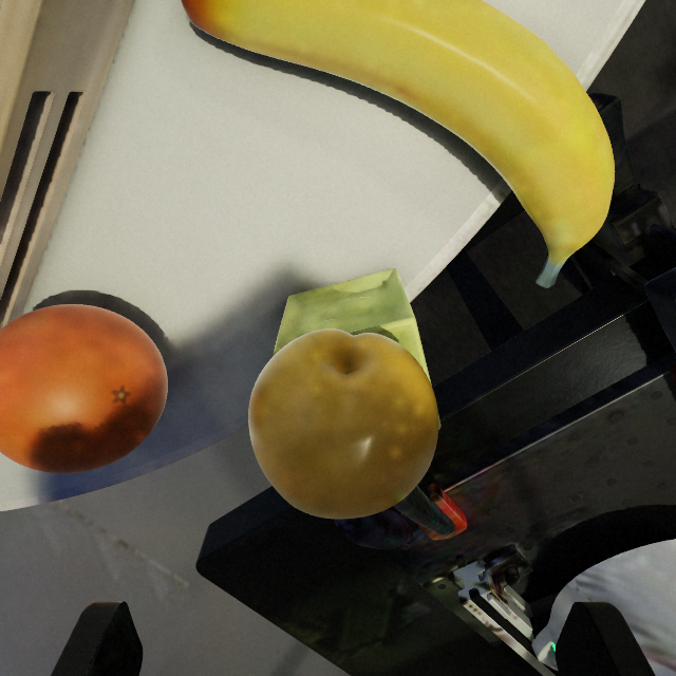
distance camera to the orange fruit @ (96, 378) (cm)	17
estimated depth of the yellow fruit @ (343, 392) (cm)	12
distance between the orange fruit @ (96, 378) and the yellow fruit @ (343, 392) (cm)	10
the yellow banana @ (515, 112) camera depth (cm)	14
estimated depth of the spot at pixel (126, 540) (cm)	92
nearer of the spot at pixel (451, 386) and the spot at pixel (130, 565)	spot at pixel (451, 386)
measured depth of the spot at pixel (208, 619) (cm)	96
